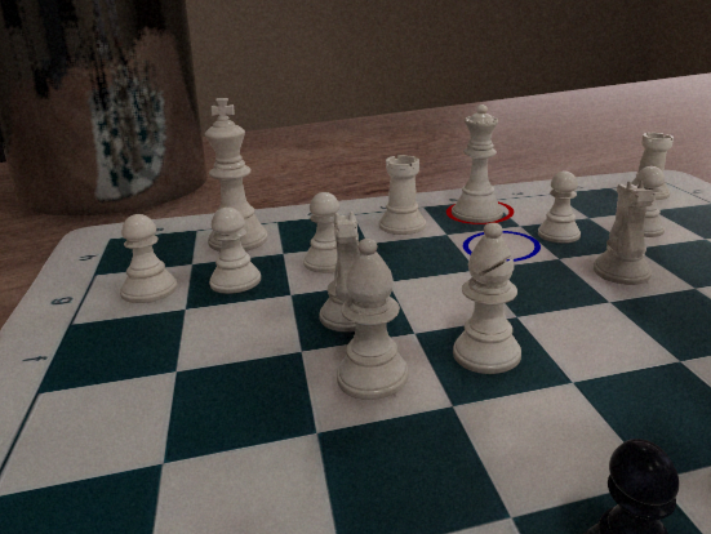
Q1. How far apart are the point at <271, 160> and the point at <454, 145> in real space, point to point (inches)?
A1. 5 inches.

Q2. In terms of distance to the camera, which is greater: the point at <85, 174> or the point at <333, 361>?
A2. The point at <85, 174>.

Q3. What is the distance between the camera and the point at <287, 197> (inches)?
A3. 13 inches.

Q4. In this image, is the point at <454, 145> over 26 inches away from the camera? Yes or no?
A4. No.

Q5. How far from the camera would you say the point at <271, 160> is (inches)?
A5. 16 inches.

